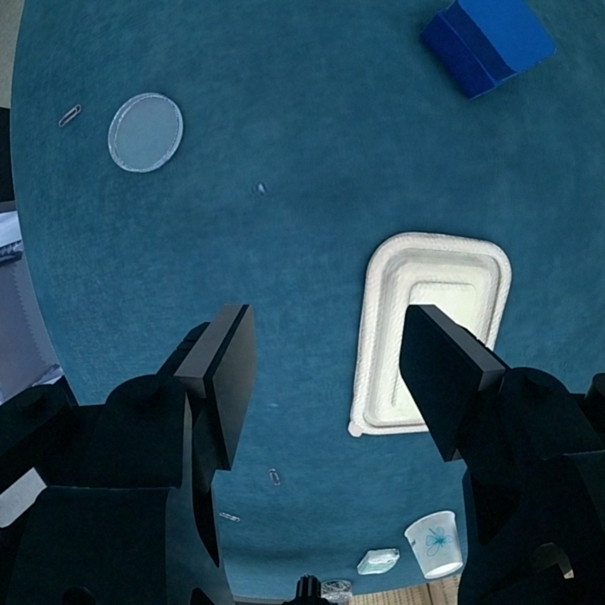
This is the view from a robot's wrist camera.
The along-axis distance from the fingertips to the clear round lid near x=143, y=117 works out to 14.3 cm.
In the pointing direction, the distance still to close between the jaws and the blue block is 10.0 cm.
The lateral shift required before the jaws line up with point x=20, y=173 is 27.6 cm to the left.
Relative to where the jaws point in the wrist view, the blue block is 14.6 cm up.
In the pointing direction, the distance still to close between the jaws and point x=235, y=70 is 14.4 cm.
From the fingertips, the distance to point x=289, y=124 comes to 16.9 cm.
